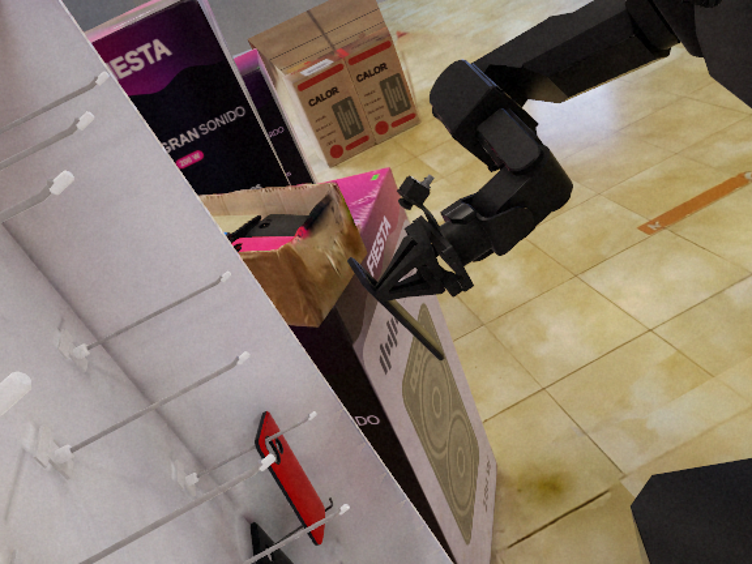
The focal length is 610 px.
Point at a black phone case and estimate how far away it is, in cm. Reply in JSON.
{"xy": [393, 304], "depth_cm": 75.3}
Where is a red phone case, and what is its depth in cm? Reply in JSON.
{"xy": [299, 490], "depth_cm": 74.4}
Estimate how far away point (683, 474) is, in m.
1.248
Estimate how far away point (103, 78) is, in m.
0.485
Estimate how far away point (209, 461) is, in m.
0.793
